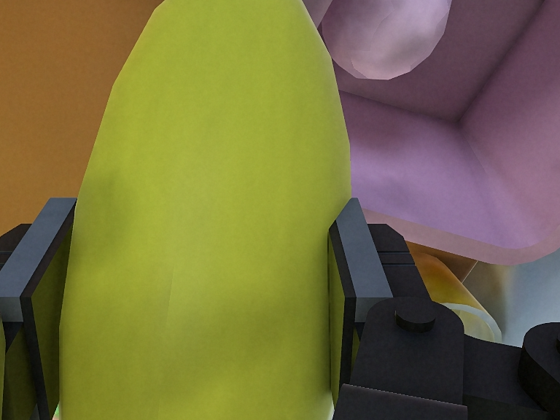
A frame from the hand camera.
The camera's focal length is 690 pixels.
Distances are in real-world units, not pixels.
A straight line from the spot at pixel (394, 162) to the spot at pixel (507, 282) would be 16.0cm long.
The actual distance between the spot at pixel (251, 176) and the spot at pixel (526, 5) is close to 28.2cm.
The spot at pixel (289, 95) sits 11.7cm from the camera.
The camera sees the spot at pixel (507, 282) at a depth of 43.9cm.
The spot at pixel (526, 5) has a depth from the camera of 34.1cm.
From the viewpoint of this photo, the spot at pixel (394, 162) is 32.5cm away.
